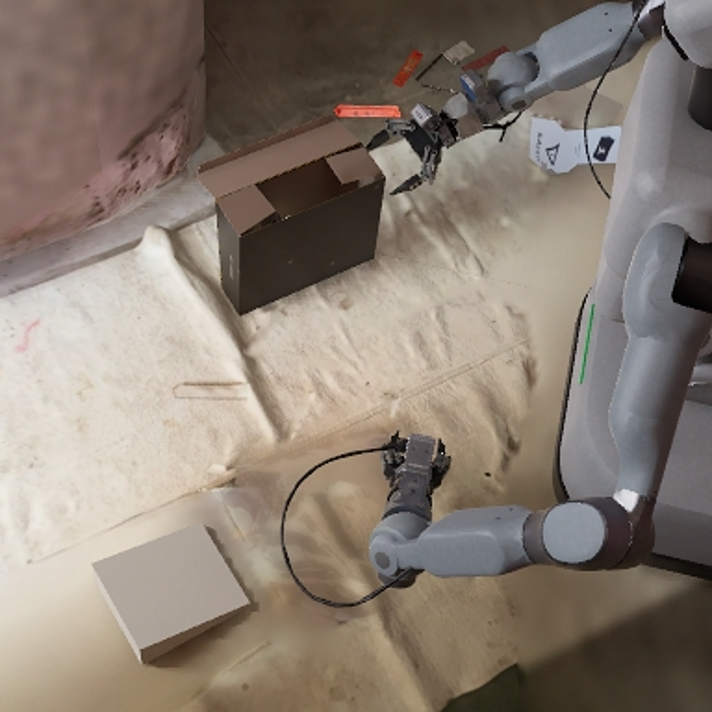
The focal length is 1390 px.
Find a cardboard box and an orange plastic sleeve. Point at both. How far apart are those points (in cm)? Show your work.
Cardboard box: at (269, 171), depth ≈ 238.3 cm
Orange plastic sleeve: at (382, 108), depth ≈ 278.9 cm
Difference in the image plane ≈ 26.3 cm
Depth difference = 278.9 − 238.3 = 40.6 cm
Total distance = √(difference in the image plane² + depth difference²) = √(26.3² + 40.6²) = 48.4 cm
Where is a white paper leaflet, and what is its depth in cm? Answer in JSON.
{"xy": [564, 145], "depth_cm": 278.9}
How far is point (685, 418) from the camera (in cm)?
218.0
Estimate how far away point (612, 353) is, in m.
2.241
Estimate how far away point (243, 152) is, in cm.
241.6
